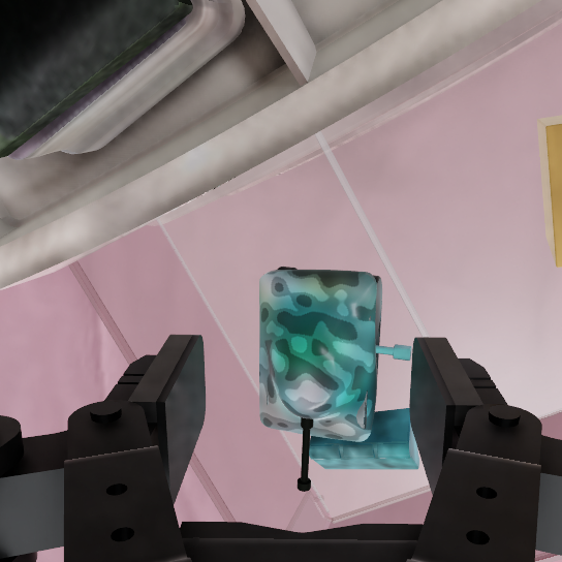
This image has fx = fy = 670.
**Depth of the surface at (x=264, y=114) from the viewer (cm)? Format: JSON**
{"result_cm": 11.5}

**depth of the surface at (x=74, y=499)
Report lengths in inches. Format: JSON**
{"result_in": 3.1}

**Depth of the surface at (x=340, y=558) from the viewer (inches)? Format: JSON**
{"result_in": 3.1}

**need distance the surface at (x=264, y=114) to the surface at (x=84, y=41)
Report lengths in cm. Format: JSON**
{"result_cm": 3.1}

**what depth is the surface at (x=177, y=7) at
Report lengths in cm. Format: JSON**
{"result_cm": 10.4}

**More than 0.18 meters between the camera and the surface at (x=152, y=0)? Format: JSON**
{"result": false}

